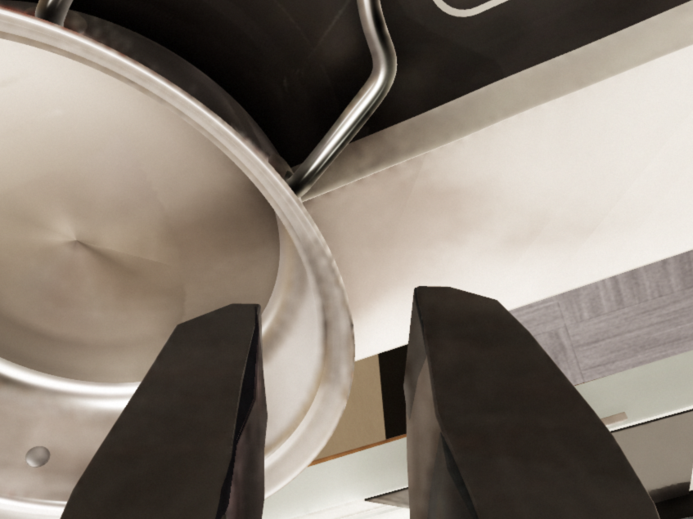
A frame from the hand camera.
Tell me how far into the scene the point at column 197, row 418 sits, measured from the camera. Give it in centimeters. About 6.7 centimeters from the camera.
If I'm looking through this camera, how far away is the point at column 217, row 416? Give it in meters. About 0.068 meters.
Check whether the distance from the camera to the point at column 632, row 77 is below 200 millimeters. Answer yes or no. Yes.
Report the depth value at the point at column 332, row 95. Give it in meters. 0.096 meters, roughly.
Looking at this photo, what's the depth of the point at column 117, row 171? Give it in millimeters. 101 millimeters, roughly.
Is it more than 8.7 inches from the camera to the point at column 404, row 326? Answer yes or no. No.
